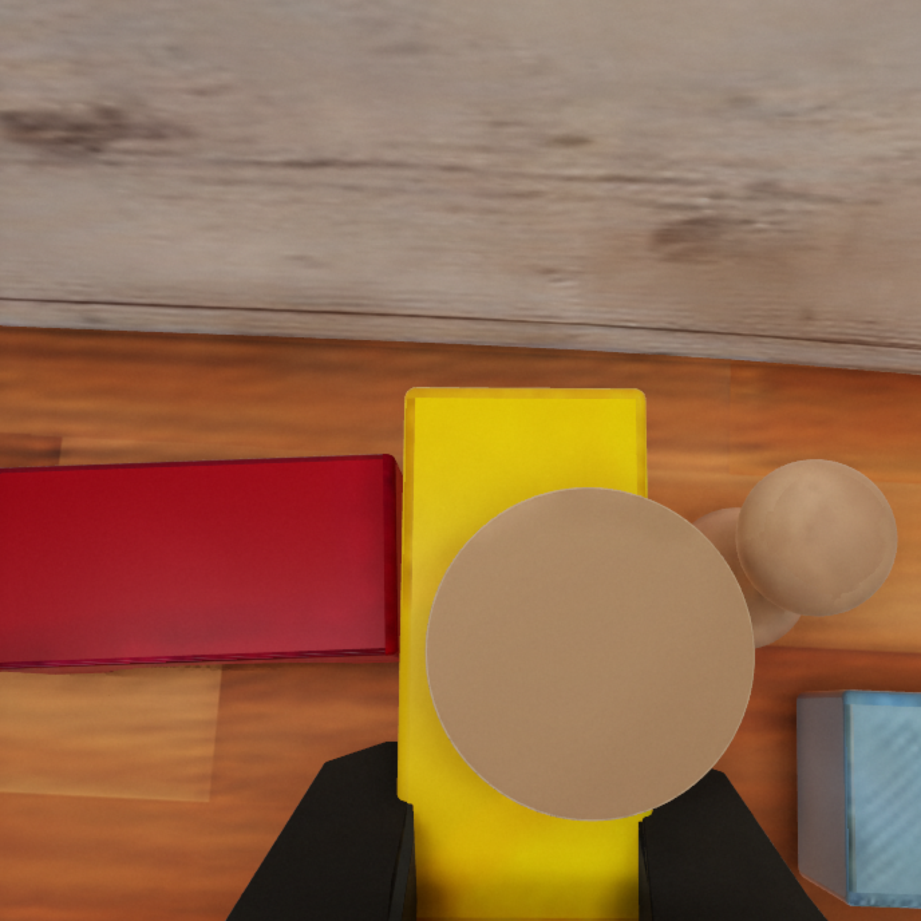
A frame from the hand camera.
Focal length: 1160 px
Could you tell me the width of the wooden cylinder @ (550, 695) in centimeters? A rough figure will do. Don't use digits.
three centimetres
